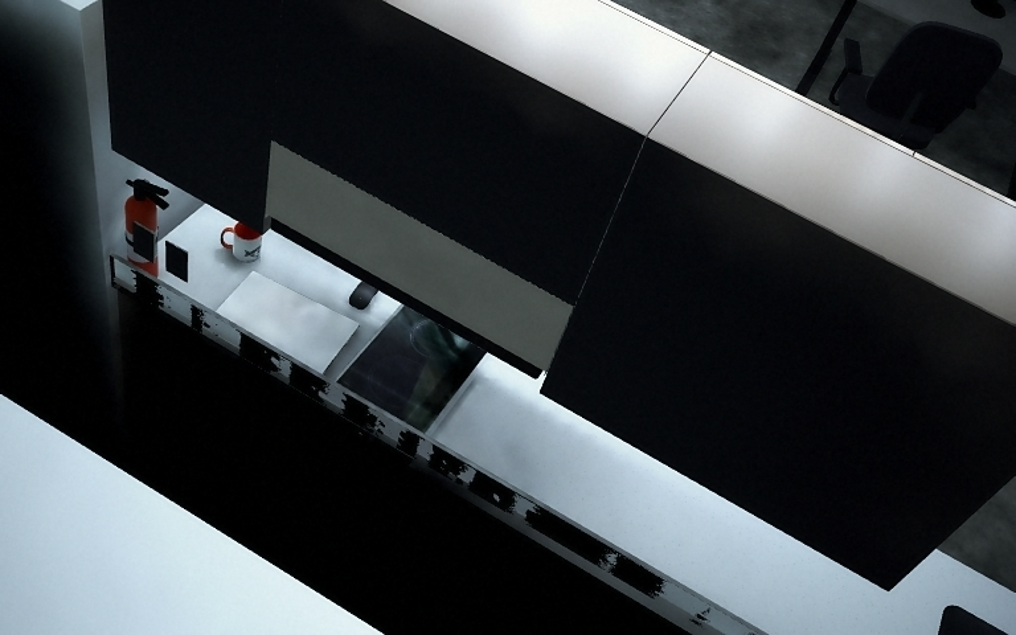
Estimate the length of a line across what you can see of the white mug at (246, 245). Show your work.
Physical size ≈ 12.5 cm
Edges: (222, 231), (260, 253)
Apparent size = √((260 - 222)² + (253 - 231)²) = 44 px
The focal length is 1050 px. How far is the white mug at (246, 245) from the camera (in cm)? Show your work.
Depth = focal length · physical size / apparent size = 1050 · 12.5 / 44 = 298.3 cm
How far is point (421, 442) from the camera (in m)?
2.771
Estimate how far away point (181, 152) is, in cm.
246.7
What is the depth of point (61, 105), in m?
2.630
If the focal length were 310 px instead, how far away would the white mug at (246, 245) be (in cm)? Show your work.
Depth = focal length · physical size / apparent size = 310 · 12.5 / 44 = 88.1 cm
